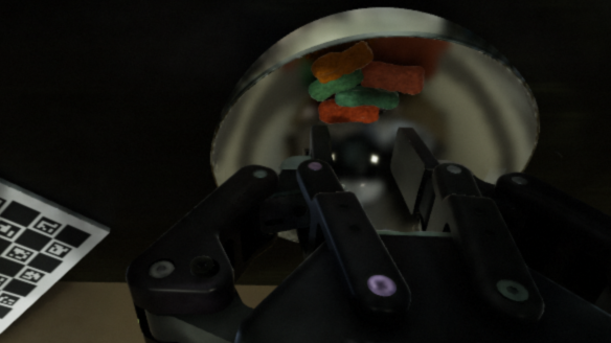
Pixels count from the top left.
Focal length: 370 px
The along-axis distance from the fingertips to the yellow-orange gummy sweet at pixel (321, 66) works out to 13 mm.
With respect to the gripper tips, the lateral displacement of the orange-red gummy sweet at pixel (360, 114) is 5 mm to the right.
To center on the spot at (130, 300), the arm must translate left.
Measured from the fingertips, the green gummy sweet at pixel (322, 91) is 32 mm away.
